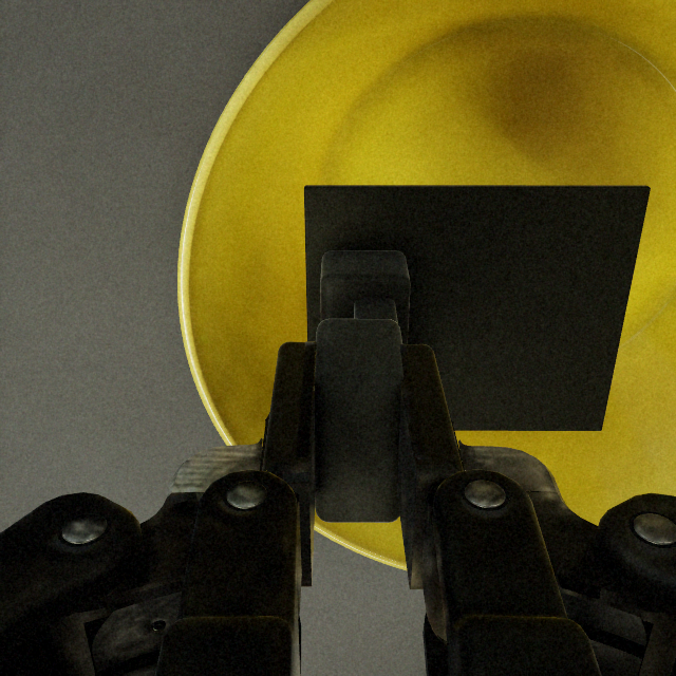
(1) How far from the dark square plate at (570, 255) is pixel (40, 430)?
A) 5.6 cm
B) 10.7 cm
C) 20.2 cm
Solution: C) 20.2 cm
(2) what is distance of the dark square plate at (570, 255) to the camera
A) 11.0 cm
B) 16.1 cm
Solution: B) 16.1 cm
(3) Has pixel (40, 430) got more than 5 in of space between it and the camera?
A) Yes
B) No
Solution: A) Yes
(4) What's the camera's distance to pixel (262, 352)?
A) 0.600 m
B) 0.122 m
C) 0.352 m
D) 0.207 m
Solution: D) 0.207 m
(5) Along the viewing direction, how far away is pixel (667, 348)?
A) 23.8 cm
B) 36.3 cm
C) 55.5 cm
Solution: A) 23.8 cm
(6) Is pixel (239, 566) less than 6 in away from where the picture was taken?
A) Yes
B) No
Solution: A) Yes
